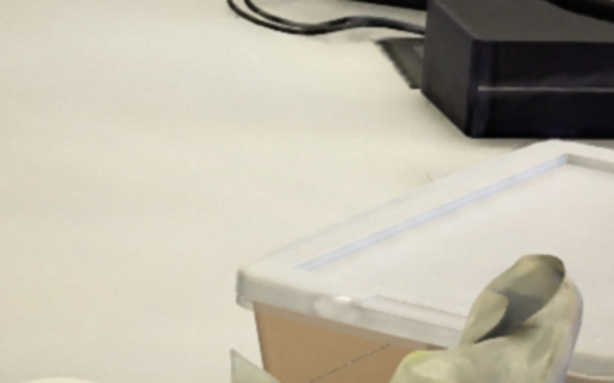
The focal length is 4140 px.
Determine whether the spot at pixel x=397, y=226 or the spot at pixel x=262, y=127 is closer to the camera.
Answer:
That's the spot at pixel x=397, y=226.
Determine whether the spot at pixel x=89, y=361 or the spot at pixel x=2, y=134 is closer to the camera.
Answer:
That's the spot at pixel x=89, y=361.
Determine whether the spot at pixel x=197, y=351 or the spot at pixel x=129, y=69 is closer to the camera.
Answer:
That's the spot at pixel x=197, y=351.
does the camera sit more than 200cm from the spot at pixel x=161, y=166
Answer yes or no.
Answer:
yes
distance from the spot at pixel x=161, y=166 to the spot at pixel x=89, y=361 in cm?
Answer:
About 40cm, straight-line.
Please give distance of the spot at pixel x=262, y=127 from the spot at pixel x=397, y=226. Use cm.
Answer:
Close to 66cm.
